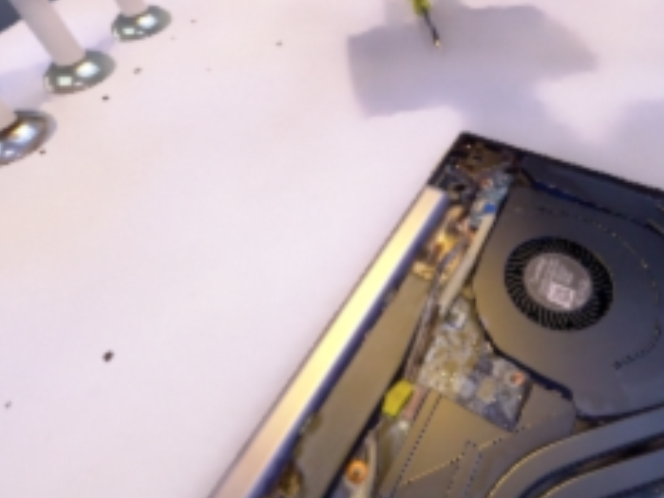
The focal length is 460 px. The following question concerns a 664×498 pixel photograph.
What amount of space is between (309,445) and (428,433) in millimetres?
38

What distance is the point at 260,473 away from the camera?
171 millimetres

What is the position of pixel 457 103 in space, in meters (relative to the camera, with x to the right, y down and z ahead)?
(0.080, -0.091, 0.267)

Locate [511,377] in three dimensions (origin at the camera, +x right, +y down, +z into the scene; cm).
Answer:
(6.4, 4.2, 16.6)

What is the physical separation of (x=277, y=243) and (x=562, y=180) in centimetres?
14.1

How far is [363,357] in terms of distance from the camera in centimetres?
18.0

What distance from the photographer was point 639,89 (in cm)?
23.6

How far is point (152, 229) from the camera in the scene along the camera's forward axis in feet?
0.874

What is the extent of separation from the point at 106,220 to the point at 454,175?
0.619ft

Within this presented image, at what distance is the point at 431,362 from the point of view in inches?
6.95

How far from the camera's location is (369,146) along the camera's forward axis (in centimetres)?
26.3

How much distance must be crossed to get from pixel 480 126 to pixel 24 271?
9.76 inches

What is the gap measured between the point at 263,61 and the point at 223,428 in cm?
25.1

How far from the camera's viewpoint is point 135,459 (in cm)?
20.2

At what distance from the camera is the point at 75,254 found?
10.59 inches

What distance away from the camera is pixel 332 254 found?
0.749 ft

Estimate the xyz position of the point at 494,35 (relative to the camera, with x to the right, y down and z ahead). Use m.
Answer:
(0.121, -0.157, 0.299)
